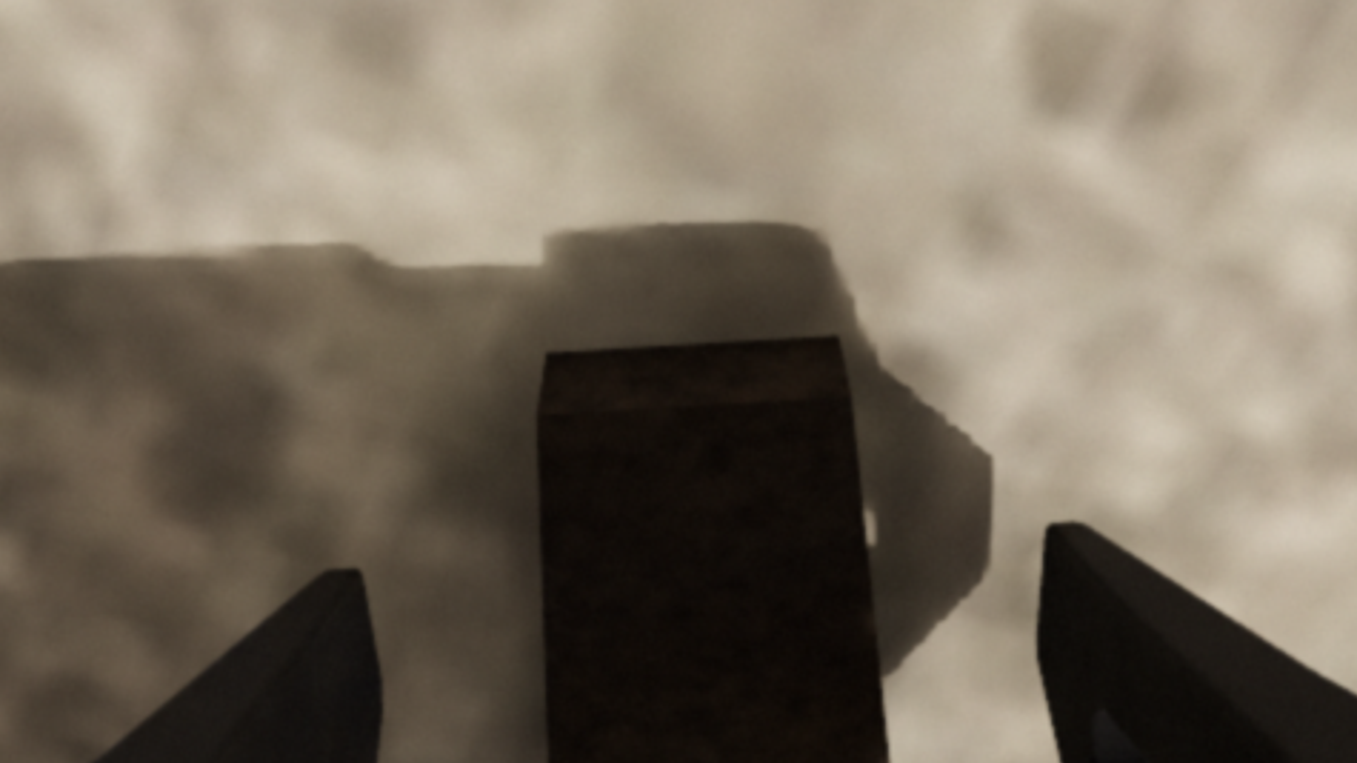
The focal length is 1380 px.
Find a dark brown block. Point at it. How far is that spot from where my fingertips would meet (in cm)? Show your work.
Where the fingertips would meet: at (711, 606), depth ~ 11.3 cm
Dark brown block: at (658, 538), depth ~ 11.3 cm
Ahead = object depth - fingertip depth = 11.3 - 11.3 = 0.0 cm
Right of the fingertips ~ -0.4 cm
Down from the fingertips ~ -0.6 cm
Total distance = sqrt(ahead**2 + right**2 + down**2) = sqrt(0.0**2 + (-0.4)**2 + (-0.6)**2) = 0.7 cm
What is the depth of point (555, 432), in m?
0.11
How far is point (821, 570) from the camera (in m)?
0.12
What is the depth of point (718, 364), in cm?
11.0
